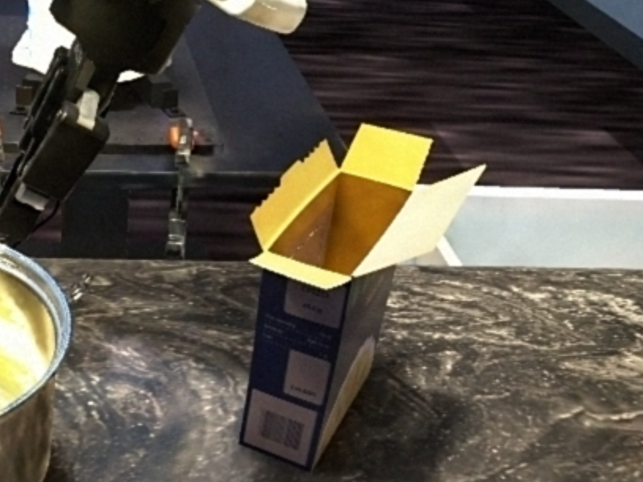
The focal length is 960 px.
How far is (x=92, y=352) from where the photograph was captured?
0.580 meters

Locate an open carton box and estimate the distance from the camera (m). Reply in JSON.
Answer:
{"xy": [356, 241], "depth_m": 0.577}

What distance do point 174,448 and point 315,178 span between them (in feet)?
0.550

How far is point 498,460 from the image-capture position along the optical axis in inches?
22.01

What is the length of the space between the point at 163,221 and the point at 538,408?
1.995 m

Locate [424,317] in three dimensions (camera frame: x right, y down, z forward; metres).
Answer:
(0.069, 0.053, 0.678)

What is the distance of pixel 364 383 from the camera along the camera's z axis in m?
0.600

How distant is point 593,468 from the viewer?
568mm

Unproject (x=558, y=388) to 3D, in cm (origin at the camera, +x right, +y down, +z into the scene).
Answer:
(14.6, 9.4, 63.1)

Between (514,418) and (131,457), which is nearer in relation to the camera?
(131,457)

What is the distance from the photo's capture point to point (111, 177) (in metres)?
0.999

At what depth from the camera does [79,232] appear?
1.134 m

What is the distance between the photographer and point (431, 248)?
44.6cm

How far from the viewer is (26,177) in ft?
1.706

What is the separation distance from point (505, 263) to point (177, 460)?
22.31 inches

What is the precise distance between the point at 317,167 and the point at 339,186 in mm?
30
